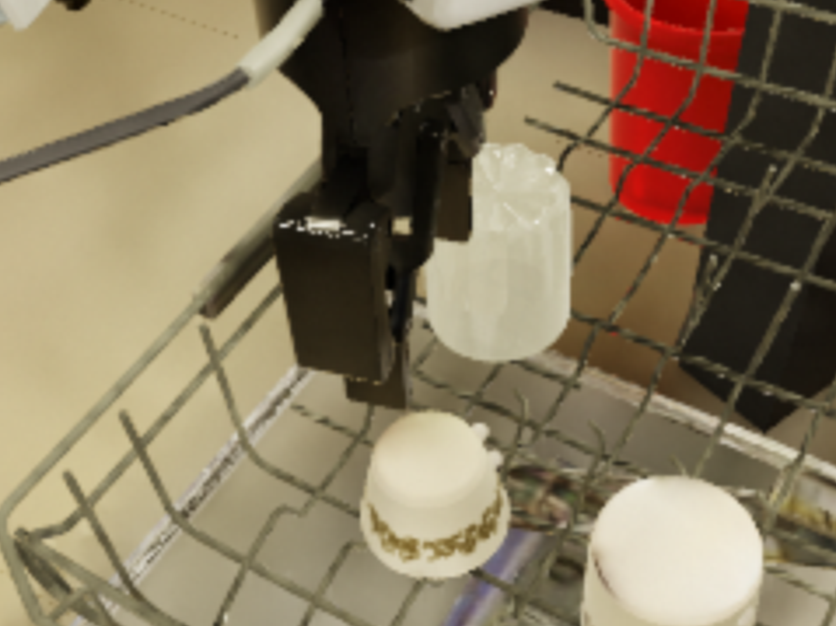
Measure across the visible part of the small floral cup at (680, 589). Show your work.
Actual size ~ 6.1 cm
Edge pixels: (584, 577), (758, 599)
Size in pixels = sqrt((758 - 584)**2 + (599 - 577)**2) = 175 px
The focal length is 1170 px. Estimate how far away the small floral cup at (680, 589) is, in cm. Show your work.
Distance from the camera = focal length * actual size / size in pixels = 1170 * 6.1 / 175 = 40.8 cm
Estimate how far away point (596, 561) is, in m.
0.427
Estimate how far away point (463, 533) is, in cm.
48.8
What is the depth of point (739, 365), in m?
1.128
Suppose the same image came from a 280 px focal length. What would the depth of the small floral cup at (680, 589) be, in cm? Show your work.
Distance from the camera = focal length * actual size / size in pixels = 280 * 6.1 / 175 = 9.8 cm
